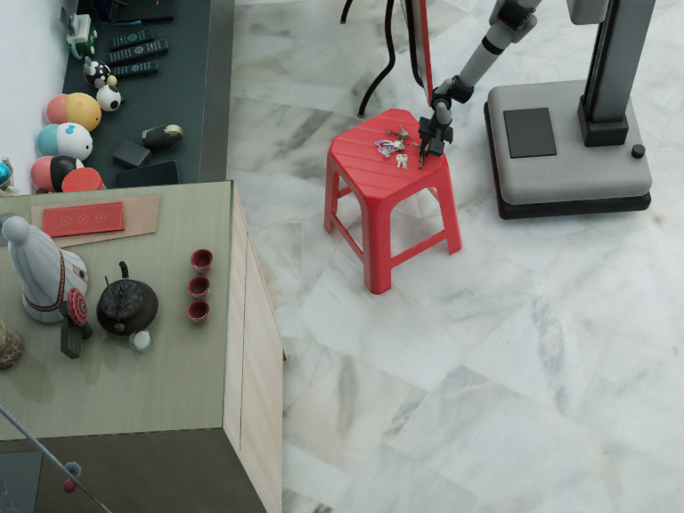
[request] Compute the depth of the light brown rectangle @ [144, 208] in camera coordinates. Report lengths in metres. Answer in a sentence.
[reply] Its depth is about 2.05 m.
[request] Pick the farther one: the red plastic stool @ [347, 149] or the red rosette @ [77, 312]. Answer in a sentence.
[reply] It would be the red plastic stool.
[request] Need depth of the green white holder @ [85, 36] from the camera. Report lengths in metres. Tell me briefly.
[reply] 2.75 m.
